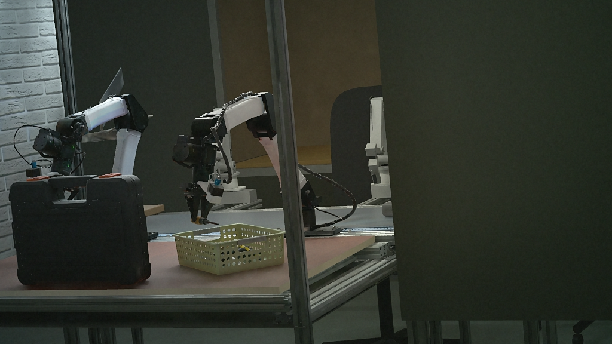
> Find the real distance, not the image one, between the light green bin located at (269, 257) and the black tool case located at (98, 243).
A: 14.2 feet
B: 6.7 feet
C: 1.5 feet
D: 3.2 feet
C
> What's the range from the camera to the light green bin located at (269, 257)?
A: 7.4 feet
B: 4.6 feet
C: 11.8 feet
C
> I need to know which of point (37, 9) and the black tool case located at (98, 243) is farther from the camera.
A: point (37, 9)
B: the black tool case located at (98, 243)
A
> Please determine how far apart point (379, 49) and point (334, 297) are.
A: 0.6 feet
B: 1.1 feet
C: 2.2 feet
C
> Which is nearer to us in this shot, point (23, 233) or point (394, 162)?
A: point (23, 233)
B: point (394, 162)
B
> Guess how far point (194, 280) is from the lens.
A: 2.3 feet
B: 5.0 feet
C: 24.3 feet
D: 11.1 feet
D
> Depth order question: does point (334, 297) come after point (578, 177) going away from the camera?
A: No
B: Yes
B
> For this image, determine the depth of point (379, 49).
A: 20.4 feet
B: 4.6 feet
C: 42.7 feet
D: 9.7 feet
D
